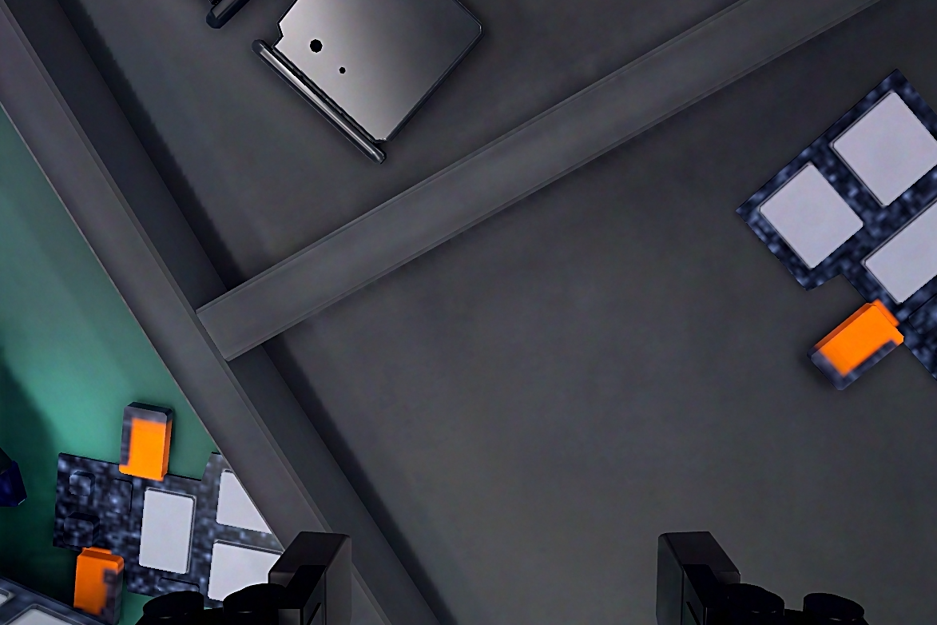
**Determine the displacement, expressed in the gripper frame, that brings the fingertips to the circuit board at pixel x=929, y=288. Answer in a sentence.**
To land the fingertips on the circuit board at pixel x=929, y=288, translate the gripper 10.3 cm to the right, 4.5 cm up and 6.6 cm forward.

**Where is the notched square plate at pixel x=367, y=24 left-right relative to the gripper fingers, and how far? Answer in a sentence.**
With respect to the gripper tips, the lateral displacement of the notched square plate at pixel x=367, y=24 is 3.2 cm to the left.

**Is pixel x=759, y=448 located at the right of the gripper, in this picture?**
Yes.

